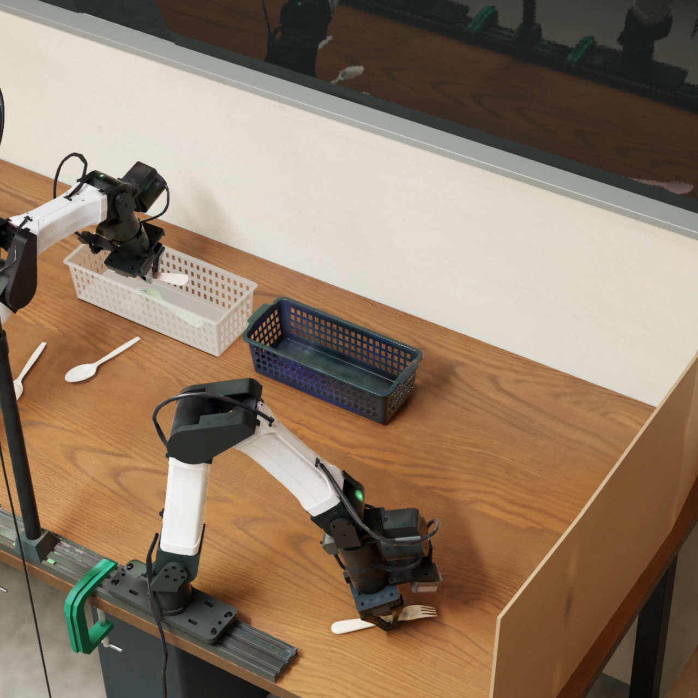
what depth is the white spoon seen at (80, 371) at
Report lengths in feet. 10.7 feet
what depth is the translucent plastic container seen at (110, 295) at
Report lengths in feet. 11.0 feet
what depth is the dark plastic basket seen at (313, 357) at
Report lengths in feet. 10.8 feet
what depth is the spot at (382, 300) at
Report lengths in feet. 11.1 feet
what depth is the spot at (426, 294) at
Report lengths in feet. 10.9 feet
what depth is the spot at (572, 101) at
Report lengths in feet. 9.6 feet
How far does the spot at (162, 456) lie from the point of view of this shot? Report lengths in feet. 10.2 feet
